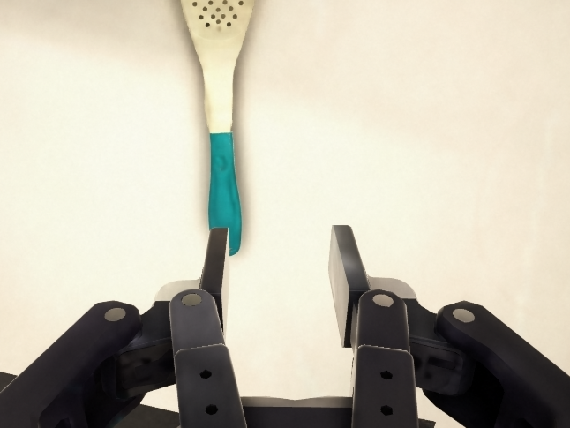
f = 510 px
Q: which direction should the robot hand go, and how much, to face the slotted spoon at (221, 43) straight on
Use mm. Write numbers in words.
A: Left twenty-six millimetres, up forty-nine millimetres.
Q: Would you say the end effector should go up or down, in its camera view, to point directly at the spot at (151, 39)?
A: Up.
Q: What's the left-right separation from the fingertips to the spot at (60, 156) in mm? Write numbers in words.
A: Left one hundred fourteen millimetres.
Q: would 60 millimetres of forward travel leave the gripper short of the slotted spoon
Yes or no?
A: Yes.
Q: How much further along its pointing direction must the tool tip go to reach the level of the spot at (60, 156) in mm? Write numbers in words.
A: One hundred nine millimetres.
Q: quick check: the spot at (151, 39) left or right of the tool tip
A: Left.
